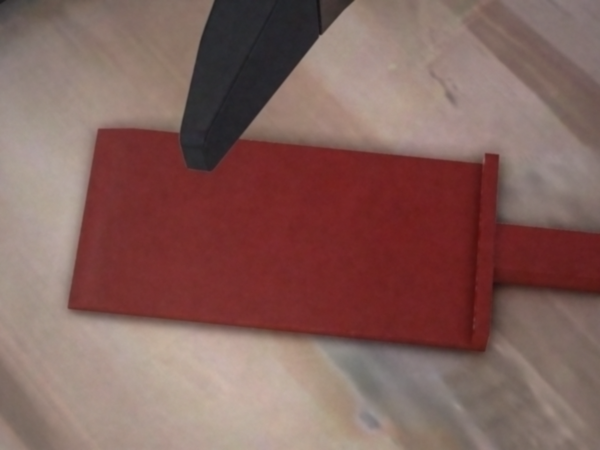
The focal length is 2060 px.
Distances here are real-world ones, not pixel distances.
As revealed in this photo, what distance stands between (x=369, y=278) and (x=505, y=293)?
0.037 meters

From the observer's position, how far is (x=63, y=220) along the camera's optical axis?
554mm

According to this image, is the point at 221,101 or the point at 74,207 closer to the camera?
the point at 221,101

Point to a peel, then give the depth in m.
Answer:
(174,252), 0.546 m

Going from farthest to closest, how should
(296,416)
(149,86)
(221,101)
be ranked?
1. (149,86)
2. (296,416)
3. (221,101)

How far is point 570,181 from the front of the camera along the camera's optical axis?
0.566 m

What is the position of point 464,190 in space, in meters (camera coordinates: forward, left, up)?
(0.559, -0.045, 0.009)

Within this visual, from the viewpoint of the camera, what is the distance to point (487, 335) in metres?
0.531

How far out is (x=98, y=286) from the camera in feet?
1.773

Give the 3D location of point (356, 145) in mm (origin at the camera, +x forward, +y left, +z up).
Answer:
(569, -16, 22)

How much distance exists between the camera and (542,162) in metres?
0.569

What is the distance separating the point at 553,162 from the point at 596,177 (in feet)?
0.041

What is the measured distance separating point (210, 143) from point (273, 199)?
259 millimetres

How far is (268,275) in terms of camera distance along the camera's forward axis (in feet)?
1.783

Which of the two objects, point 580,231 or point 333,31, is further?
point 333,31

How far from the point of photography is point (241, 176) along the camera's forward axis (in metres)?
0.558

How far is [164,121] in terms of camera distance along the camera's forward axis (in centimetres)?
57.1

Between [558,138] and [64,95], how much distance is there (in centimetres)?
13.8
